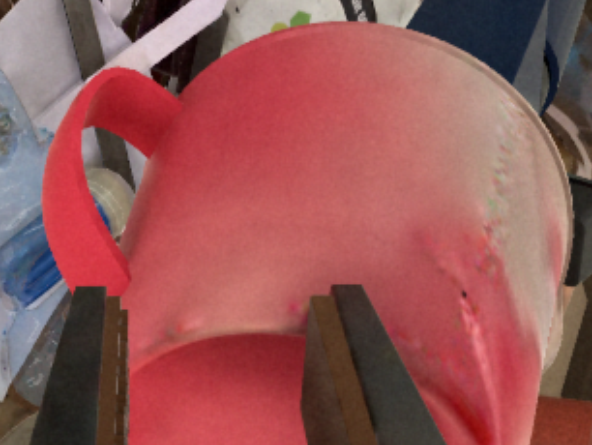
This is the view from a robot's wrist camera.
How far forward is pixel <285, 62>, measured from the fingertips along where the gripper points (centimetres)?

6.7 centimetres

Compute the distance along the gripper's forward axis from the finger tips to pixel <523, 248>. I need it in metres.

0.036 metres

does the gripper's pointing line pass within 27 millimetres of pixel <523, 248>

no

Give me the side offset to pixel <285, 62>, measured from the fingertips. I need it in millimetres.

right 16 millimetres

